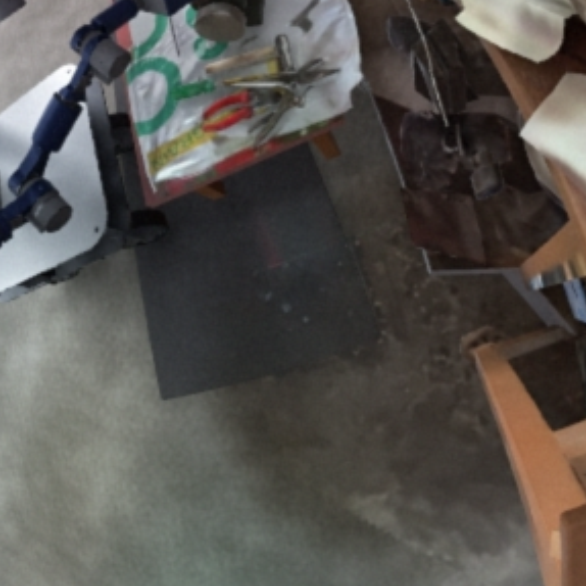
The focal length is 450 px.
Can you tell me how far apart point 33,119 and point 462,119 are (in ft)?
3.37

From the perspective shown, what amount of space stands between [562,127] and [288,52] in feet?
2.35

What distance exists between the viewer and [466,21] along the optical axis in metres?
0.23

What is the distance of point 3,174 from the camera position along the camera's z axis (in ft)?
3.31

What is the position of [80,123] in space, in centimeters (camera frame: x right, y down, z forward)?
(-49.8, -38.6, 92.8)

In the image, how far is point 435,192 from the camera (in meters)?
0.81

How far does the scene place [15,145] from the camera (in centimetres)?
99.8

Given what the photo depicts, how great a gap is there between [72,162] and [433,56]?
81.0 cm

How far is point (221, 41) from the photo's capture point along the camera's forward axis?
854 mm

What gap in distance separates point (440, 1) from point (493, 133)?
0.36 m

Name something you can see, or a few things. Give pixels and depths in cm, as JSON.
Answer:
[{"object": "grey engine block", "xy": [233, 9], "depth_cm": 75.5}]

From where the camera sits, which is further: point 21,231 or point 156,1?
point 21,231

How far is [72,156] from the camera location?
3.055ft

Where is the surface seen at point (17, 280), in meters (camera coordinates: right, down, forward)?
(-0.667, -0.002, 0.974)

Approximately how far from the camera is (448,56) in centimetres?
64.5

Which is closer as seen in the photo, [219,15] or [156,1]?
[156,1]

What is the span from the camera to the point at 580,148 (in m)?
0.23
